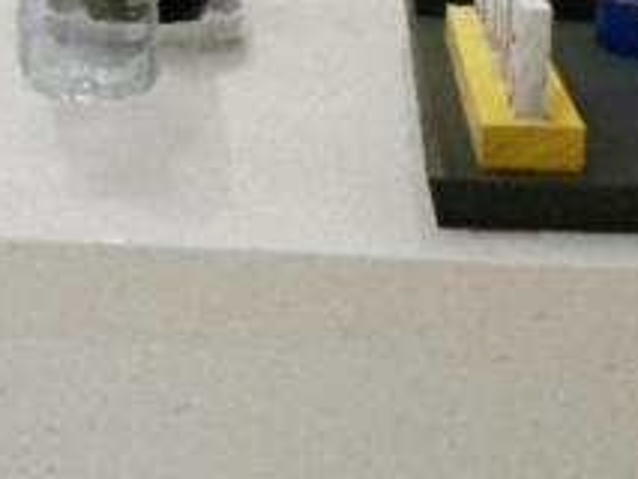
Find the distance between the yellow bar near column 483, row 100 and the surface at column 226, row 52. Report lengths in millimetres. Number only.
201
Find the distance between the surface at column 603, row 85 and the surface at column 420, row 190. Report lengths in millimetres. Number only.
179
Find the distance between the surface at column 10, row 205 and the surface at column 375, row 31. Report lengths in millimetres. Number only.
331
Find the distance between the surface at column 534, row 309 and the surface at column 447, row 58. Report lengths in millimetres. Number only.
270
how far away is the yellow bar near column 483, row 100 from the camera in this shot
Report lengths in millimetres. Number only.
612
